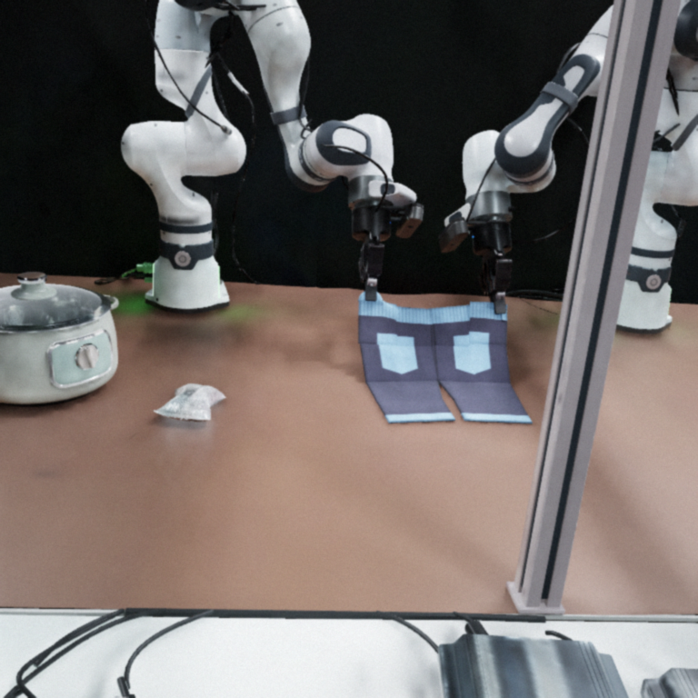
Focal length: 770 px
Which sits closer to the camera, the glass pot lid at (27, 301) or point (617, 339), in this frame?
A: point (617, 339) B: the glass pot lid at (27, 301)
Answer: B
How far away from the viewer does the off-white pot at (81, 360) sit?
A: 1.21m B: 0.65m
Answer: A
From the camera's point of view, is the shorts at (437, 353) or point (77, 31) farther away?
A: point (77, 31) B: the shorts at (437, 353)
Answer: A
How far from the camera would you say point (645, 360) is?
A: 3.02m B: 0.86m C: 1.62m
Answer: C
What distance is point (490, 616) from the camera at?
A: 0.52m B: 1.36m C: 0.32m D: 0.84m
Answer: D
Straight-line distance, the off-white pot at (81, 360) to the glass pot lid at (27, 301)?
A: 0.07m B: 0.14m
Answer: B
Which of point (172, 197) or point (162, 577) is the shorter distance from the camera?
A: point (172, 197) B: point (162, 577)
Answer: B
